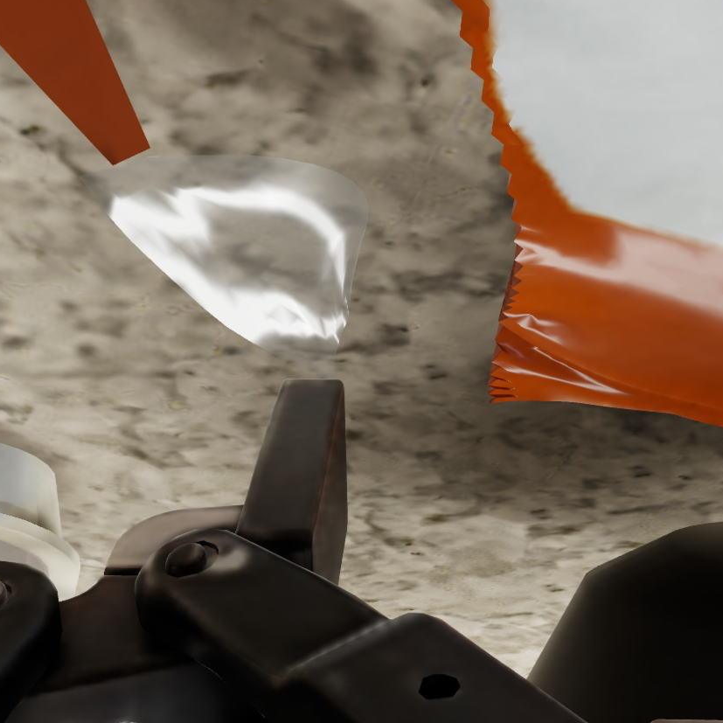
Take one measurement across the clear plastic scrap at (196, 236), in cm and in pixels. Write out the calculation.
Actual span ≈ 3.8 cm
Endpoints: (104, 211), (352, 280)
Span in pixels = √((352 - 104)² + (280 - 211)²) = 257 px
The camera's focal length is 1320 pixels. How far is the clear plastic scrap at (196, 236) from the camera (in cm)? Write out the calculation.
Depth = focal length × actual span / span in pixels = 1320 × 3.8 / 257 = 19.5 cm
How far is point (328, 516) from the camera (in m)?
0.136
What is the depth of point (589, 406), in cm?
29.5
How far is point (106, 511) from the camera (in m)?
0.352
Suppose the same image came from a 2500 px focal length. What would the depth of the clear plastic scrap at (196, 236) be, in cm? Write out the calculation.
Depth = focal length × actual span / span in pixels = 2500 × 3.8 / 257 = 37.0 cm
